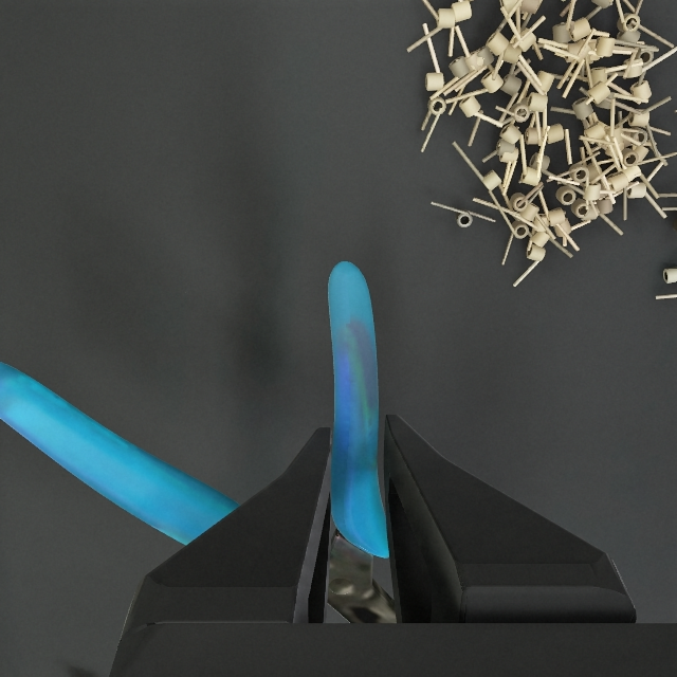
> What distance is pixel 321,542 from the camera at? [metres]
Roughly 0.138 m
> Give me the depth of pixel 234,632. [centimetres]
Roughly 7.4 cm
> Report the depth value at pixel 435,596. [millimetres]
Roughly 92 mm
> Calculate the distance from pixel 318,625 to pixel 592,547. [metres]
Roughly 0.034 m
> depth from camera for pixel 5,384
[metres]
Roughly 0.144 m
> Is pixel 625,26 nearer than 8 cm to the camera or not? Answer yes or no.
No
